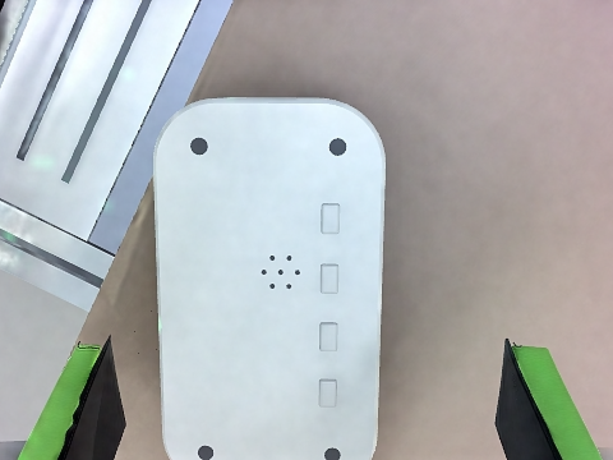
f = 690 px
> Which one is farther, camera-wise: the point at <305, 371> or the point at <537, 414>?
the point at <305, 371>
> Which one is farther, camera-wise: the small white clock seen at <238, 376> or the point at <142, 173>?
the point at <142, 173>
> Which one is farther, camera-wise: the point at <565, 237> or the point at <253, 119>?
the point at <565, 237>
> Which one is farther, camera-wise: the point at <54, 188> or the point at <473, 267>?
the point at <54, 188>
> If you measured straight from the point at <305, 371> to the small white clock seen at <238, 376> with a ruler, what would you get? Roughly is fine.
2 cm
